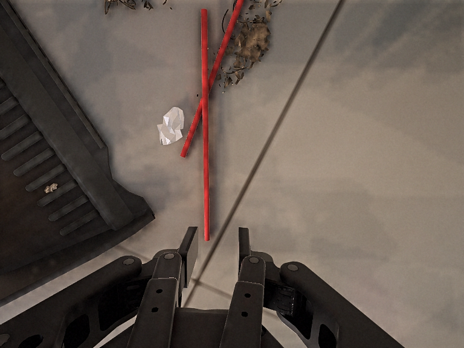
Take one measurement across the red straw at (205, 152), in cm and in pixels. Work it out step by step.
Physical span ≈ 21.4 cm
Endpoints: (204, 8), (206, 241)
Apparent span = √((206 − 204)² + (241 − 8)²) = 233 px
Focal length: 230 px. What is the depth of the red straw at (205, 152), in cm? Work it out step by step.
Distance = focal length × physical span / apparent span = 230 × 21.4 / 233 = 21.1 cm
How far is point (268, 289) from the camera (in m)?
0.110
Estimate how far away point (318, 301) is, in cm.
9.1
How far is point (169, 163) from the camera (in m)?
0.231
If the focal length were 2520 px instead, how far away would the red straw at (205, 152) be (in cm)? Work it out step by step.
Distance = focal length × physical span / apparent span = 2520 × 21.4 / 233 = 231.5 cm
